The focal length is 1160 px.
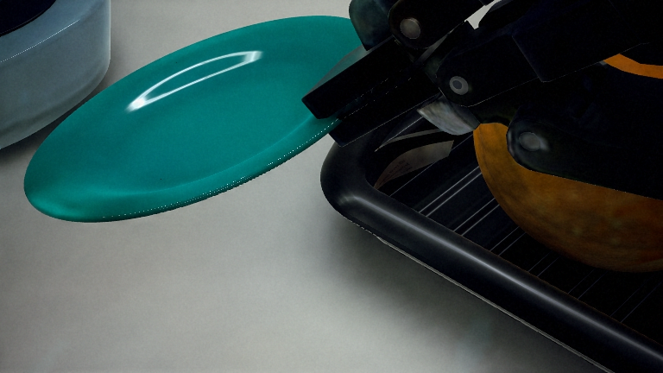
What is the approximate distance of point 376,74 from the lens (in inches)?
10.00

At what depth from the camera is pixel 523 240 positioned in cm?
43.4

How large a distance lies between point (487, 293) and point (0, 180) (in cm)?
22.2

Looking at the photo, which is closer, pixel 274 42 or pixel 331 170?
pixel 274 42

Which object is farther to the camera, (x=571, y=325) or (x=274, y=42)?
(x=571, y=325)

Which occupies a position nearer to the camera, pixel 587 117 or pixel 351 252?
pixel 587 117

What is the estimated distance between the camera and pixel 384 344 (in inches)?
15.75

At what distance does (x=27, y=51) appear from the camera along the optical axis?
483 millimetres

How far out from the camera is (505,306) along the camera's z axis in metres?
0.374

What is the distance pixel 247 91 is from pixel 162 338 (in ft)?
0.416

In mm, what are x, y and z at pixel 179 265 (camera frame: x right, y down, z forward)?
(-58, 30, 439)

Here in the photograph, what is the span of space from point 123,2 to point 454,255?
28.2cm

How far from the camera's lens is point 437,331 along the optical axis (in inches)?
15.87

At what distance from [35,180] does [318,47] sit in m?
0.083

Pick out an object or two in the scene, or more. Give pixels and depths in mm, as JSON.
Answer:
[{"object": "teal plate", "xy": [181, 154], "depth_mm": 298}]

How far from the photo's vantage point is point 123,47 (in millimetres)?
564

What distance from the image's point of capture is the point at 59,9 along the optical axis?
50.7cm

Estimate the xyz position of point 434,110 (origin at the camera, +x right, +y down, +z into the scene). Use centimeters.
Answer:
(2.2, -1.7, 25.2)
